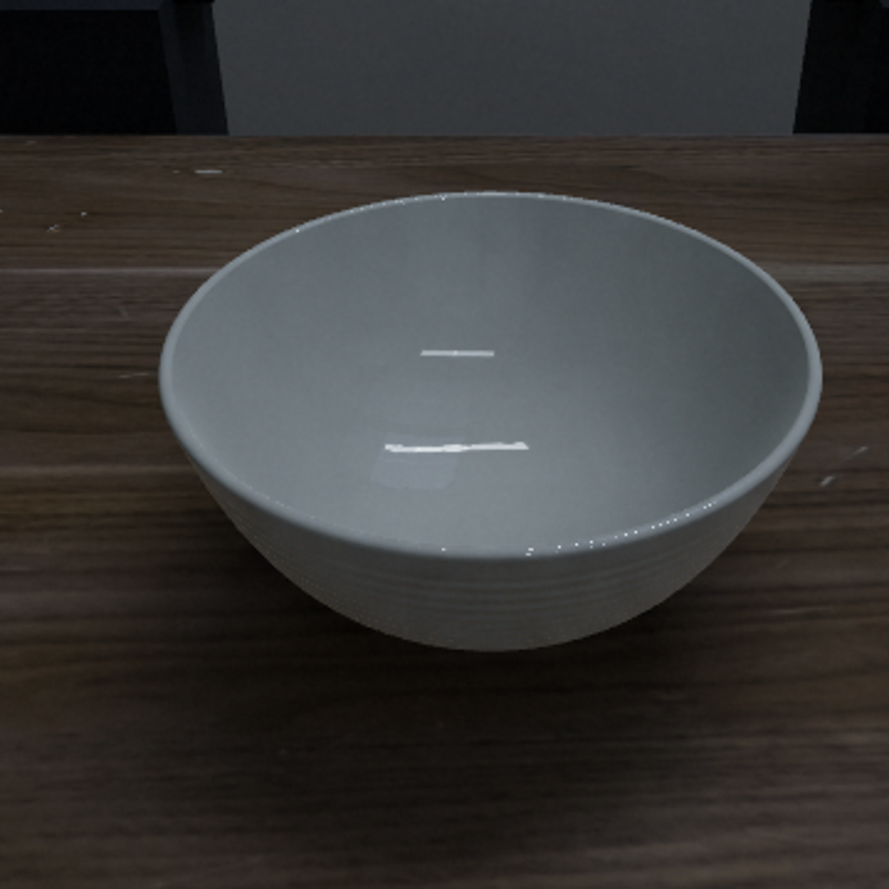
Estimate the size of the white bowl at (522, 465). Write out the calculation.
Real span: about 13.0 cm
Edge pixels: (167, 422), (812, 422)
Span in pixels = 812 - 167 = 645 px
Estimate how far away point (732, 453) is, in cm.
30.4
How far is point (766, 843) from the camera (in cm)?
26.1
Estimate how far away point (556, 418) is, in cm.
34.3
